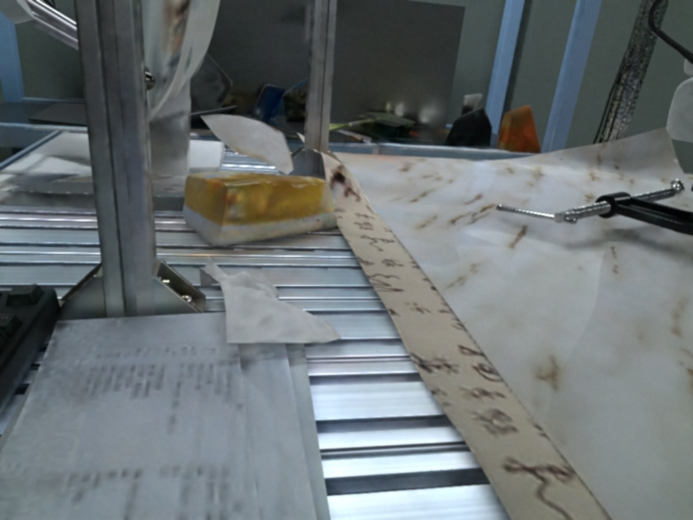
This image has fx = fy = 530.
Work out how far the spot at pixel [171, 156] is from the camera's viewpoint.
61.5 cm
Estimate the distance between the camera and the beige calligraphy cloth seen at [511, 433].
27.5 cm
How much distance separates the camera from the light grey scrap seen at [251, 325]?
32.8 cm
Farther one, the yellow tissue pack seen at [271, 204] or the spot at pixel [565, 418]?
the yellow tissue pack seen at [271, 204]
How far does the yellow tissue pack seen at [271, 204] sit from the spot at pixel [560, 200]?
43.2 cm
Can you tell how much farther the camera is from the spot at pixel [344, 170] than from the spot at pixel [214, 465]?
37.7 cm
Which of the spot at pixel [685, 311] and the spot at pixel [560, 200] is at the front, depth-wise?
the spot at pixel [685, 311]
